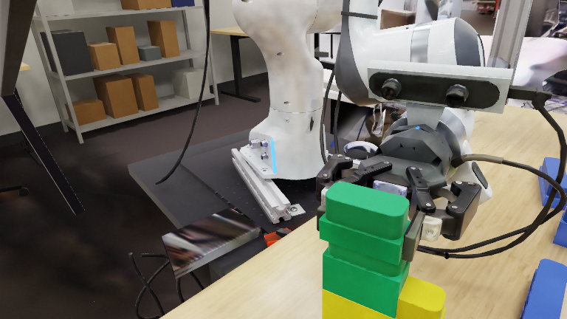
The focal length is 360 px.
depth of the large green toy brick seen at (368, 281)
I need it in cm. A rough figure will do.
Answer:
I'd estimate 28 cm.
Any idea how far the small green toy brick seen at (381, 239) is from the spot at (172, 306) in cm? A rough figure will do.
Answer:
Estimated: 139 cm.
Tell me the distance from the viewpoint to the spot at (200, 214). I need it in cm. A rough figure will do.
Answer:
77 cm.
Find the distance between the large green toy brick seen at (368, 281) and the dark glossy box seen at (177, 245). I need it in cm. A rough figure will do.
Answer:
roughly 45 cm
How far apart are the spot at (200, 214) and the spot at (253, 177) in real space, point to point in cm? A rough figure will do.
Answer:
roughly 14 cm
